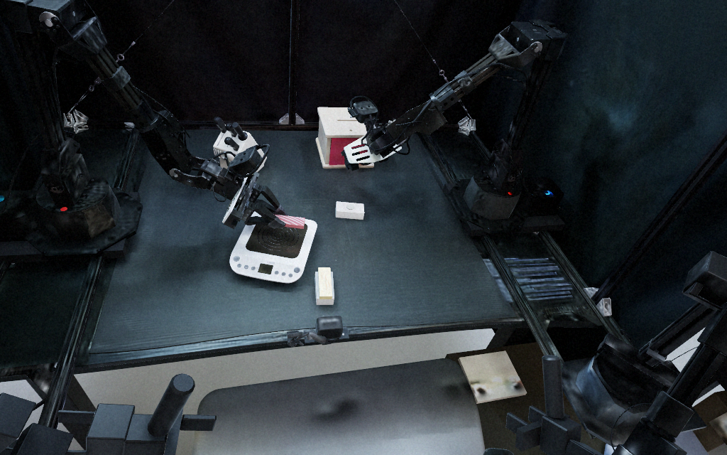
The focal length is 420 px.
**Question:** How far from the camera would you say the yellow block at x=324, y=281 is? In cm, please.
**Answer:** 85.2 cm.

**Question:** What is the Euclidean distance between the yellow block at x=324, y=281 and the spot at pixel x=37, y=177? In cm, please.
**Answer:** 73.8 cm.

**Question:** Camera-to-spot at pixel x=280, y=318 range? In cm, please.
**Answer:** 81.4 cm.

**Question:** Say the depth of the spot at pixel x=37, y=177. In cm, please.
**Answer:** 99.2 cm.

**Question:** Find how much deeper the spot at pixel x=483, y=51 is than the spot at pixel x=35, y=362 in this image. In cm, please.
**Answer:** 60.1 cm.

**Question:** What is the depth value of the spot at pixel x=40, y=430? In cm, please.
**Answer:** 41.5 cm.

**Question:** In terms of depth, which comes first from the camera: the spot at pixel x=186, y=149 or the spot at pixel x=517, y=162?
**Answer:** The spot at pixel x=186, y=149.

